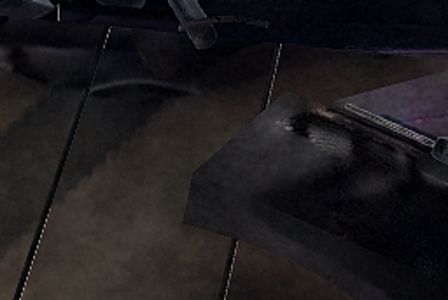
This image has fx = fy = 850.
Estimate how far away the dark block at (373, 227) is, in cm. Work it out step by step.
Actual span ≈ 13.4 cm
Edge pixels: (344, 290), (414, 142)
Span in pixels = sqrt((414 - 344)^2 + (290 - 142)^2) = 164 px
Distance = focal length * actual span / span in pixels = 850 * 13.4 / 164 = 69.5 cm
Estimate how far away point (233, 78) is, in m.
0.837
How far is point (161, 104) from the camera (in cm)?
83.2
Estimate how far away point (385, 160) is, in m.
0.675
